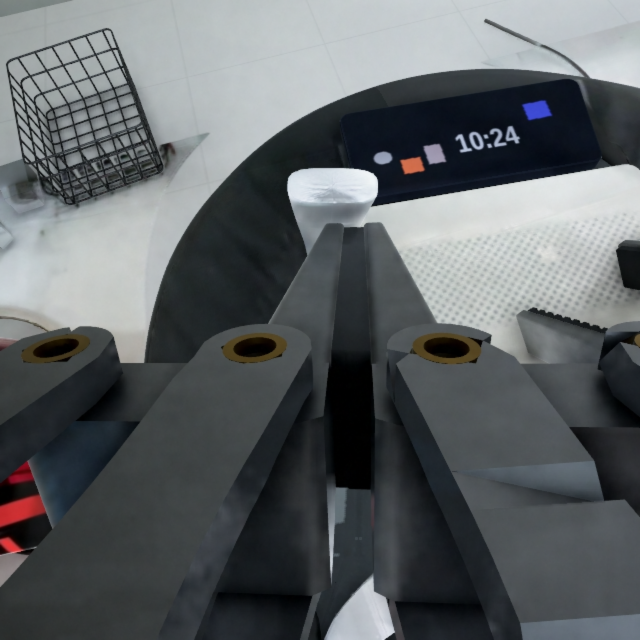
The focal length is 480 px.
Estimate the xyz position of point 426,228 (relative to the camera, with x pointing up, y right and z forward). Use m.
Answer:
(0.046, 0.054, 0.242)

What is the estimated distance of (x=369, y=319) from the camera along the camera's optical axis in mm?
63

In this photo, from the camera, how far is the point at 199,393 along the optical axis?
38 mm

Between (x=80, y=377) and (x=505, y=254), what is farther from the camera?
(x=505, y=254)

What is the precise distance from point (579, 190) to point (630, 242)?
0.162ft

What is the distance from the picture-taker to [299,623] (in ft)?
0.158

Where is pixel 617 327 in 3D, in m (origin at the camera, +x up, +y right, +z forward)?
(-0.001, 0.028, 0.045)

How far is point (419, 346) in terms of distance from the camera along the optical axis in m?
0.043

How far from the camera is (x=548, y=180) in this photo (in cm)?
24.9

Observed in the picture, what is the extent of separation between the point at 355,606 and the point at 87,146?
0.945 meters

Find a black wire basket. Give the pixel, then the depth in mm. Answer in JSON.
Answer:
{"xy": [123, 179], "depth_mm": 835}

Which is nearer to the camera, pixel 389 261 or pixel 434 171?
pixel 389 261

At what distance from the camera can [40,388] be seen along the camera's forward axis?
3.9 cm

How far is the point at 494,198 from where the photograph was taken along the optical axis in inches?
9.72

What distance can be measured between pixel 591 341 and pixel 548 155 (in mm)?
157

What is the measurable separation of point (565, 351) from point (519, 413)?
168 millimetres

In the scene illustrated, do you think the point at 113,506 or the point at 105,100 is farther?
the point at 105,100

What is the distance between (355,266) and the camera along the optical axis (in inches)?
3.27

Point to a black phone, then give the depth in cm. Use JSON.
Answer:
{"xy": [527, 135], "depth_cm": 28.5}
